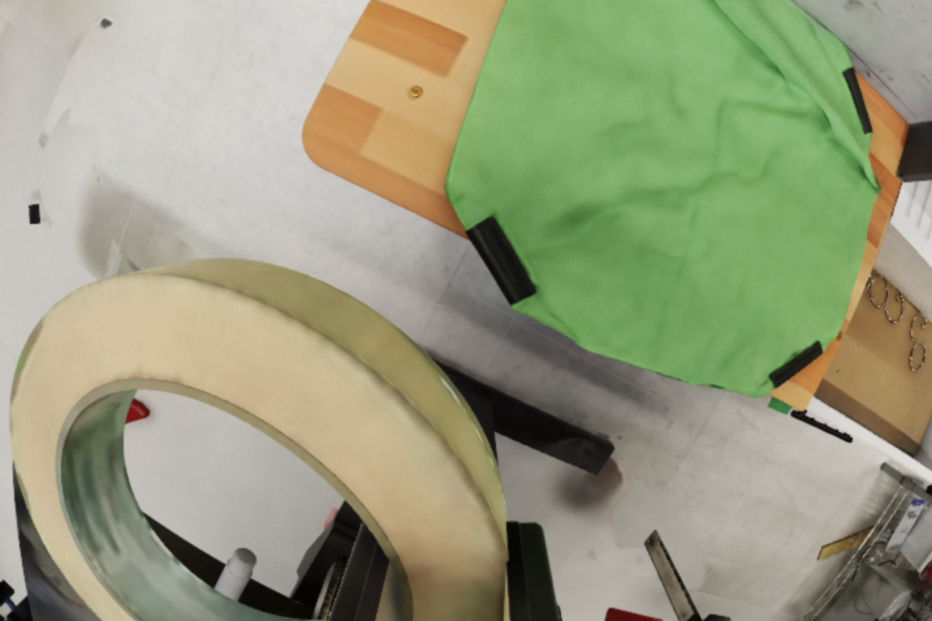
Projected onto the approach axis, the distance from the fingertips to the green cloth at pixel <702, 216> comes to 0.199 metres.
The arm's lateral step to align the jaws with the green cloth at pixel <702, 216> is 0.142 metres to the right.
